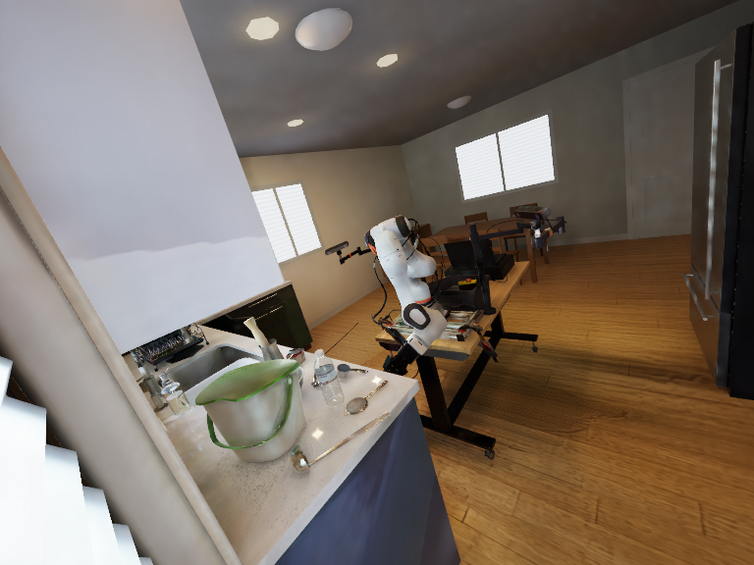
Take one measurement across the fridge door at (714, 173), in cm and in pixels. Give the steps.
Real span ≈ 120.4 cm
Opposite edges: (706, 299), (724, 38)
Span in the image = √((724 − 706)² + (299 − 38)²) = 262 px
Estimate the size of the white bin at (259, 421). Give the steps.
Real span ≈ 28.2 cm
Opposite edges: (207, 418), (303, 406)
Span in the image = √((303 − 207)² + (418 − 406)²) = 97 px
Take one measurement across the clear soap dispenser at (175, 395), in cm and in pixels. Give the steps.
Real span ≈ 19.6 cm
Opposite edges: (161, 373), (186, 413)
Span in the image = √((186 − 161)² + (413 − 373)²) = 47 px
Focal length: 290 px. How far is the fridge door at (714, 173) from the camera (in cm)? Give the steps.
Depth = focal length × real span ÷ span in the image = 290 × 120.4 ÷ 262 = 133.3 cm
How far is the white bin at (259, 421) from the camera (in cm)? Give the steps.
Depth = focal length × real span ÷ span in the image = 290 × 28.2 ÷ 97 = 84.3 cm
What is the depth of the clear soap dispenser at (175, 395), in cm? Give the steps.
Depth = focal length × real span ÷ span in the image = 290 × 19.6 ÷ 47 = 120.9 cm
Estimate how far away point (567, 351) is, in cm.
229.8
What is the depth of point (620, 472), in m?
1.384
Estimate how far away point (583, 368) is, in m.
2.084
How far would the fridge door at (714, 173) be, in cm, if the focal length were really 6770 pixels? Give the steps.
Depth = focal length × real span ÷ span in the image = 6770 × 120.4 ÷ 262 = 3111.1 cm
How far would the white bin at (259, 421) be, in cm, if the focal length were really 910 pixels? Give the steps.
Depth = focal length × real span ÷ span in the image = 910 × 28.2 ÷ 97 = 264.6 cm
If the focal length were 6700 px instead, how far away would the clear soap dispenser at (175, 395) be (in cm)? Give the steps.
Depth = focal length × real span ÷ span in the image = 6700 × 19.6 ÷ 47 = 2794.0 cm
